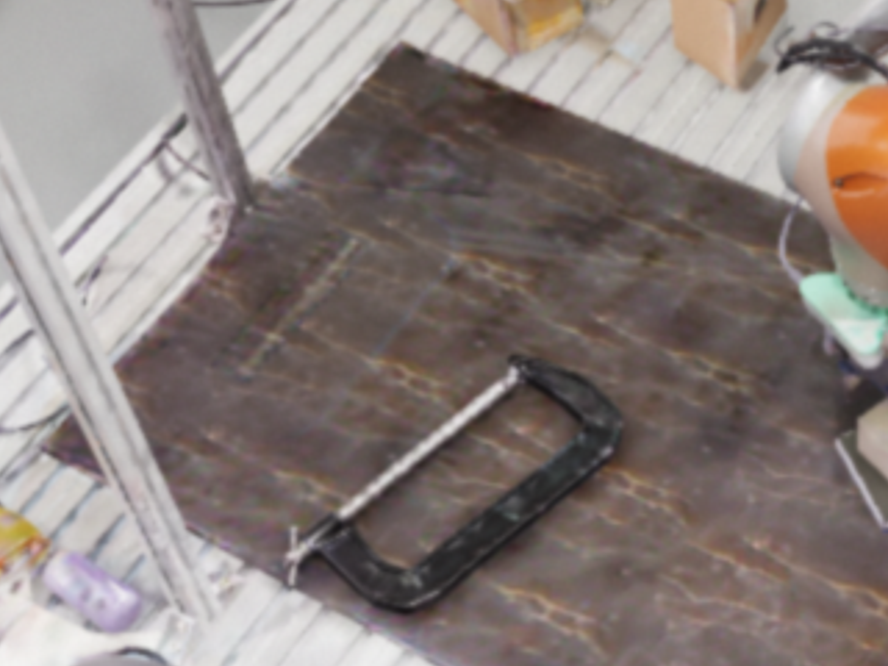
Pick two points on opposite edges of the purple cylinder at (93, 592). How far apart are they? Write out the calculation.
Actual span ≈ 9.7 cm
Endpoints: (49, 560), (134, 621)
Span in the image = √((134 − 49)² + (621 − 560)²) = 105 px
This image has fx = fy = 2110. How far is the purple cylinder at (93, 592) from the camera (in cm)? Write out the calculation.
Distance = focal length × actual span / span in the image = 2110 × 9.7 / 105 = 194.9 cm
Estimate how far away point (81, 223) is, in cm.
221.0
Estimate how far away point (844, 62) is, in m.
1.63
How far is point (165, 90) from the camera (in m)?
3.35
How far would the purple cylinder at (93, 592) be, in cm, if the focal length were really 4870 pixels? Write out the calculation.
Distance = focal length × actual span / span in the image = 4870 × 9.7 / 105 = 449.9 cm
